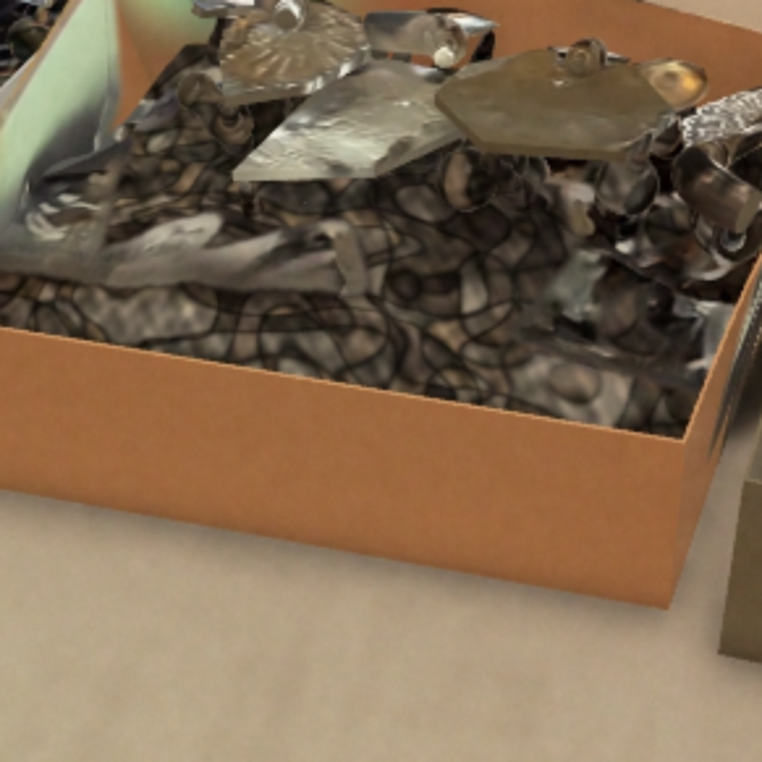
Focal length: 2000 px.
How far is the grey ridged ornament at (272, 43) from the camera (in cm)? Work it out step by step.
True size ≈ 6.9 cm
Edge pixels: (220, 52), (363, 28)
Apparent size = √((363 - 220)² + (52 - 28)²) = 145 px
Depth = focal length × true size / apparent size = 2000 × 6.9 / 145 = 95.2 cm
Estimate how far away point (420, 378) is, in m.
0.82
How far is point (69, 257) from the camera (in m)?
0.88
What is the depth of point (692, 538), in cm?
84.8
